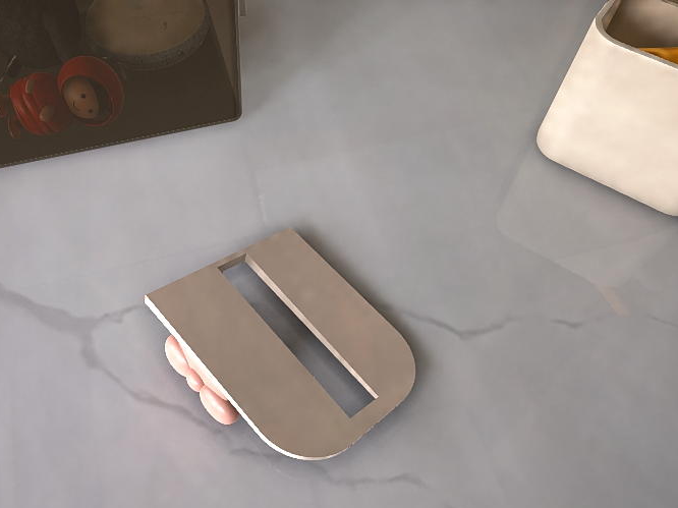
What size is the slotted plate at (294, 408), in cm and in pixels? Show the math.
Physical size ≈ 13.8 cm
Opposite edges: (210, 263), (359, 437)
Size in pixels = √((359 − 210)² + (437 − 263)²) = 229 px
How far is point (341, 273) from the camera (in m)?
0.379
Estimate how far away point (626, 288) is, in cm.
37.0
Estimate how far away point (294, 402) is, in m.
0.306
